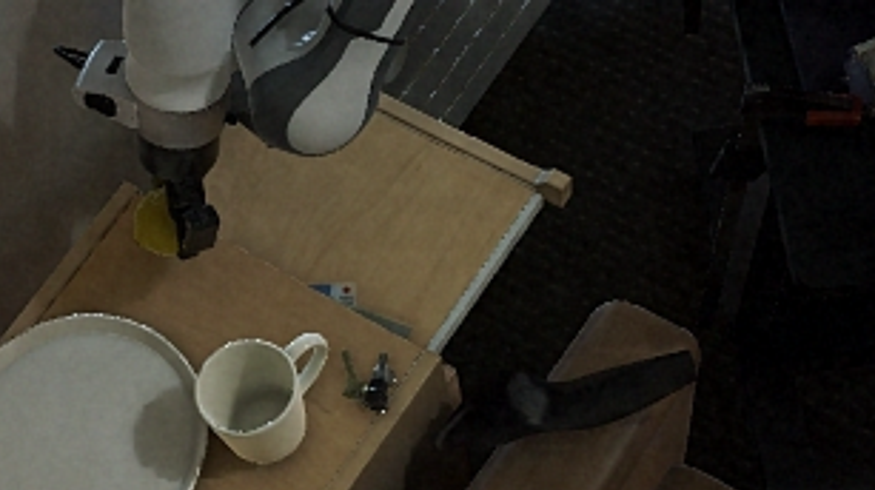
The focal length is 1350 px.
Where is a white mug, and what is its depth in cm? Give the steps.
Location: (243, 405)
Edge pixels: (236, 452), (269, 342)
Apparent size = sqrt((269 - 236)^2 + (452 - 342)^2) = 115 px
True size ≈ 10.5 cm
Distance = focal length * true size / apparent size = 1350 * 10.5 / 115 = 123.3 cm
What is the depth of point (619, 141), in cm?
217.3
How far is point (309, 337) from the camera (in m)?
1.209
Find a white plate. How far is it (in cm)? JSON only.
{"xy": [61, 454], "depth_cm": 130.0}
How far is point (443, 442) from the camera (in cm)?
130.6
